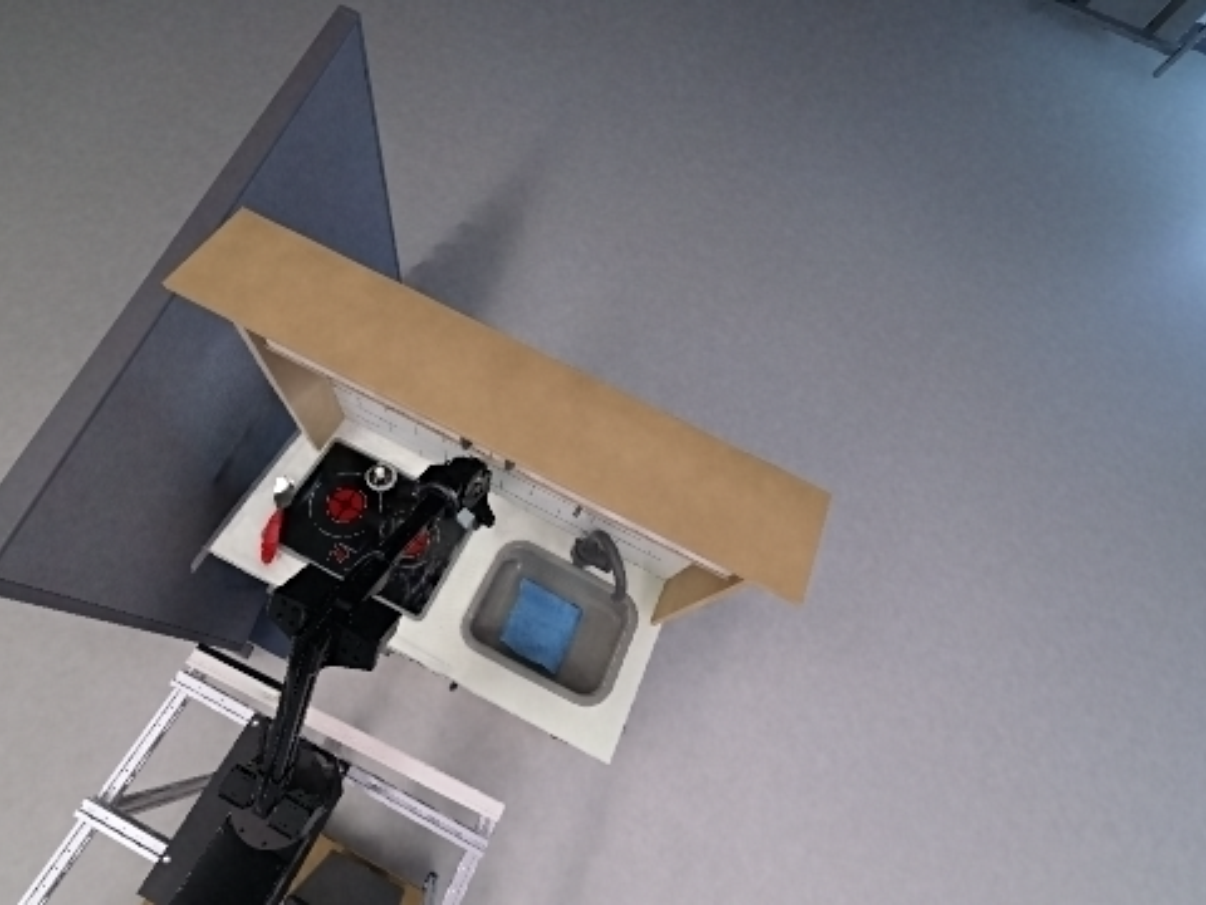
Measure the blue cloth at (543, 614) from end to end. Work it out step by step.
Actual size ≈ 11.0 cm
Edges: (523, 655), (554, 593)
Apparent size = √((554 - 523)² + (655 - 593)²) = 69 px
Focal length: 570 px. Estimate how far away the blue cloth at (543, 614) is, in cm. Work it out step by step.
Depth = focal length · actual size / apparent size = 570 · 11.0 / 69 = 90.9 cm
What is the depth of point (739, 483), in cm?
52.3
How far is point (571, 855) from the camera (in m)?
1.201
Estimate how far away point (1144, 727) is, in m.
1.484
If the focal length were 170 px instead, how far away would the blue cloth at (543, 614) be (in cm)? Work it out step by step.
Depth = focal length · actual size / apparent size = 170 · 11.0 / 69 = 27.1 cm
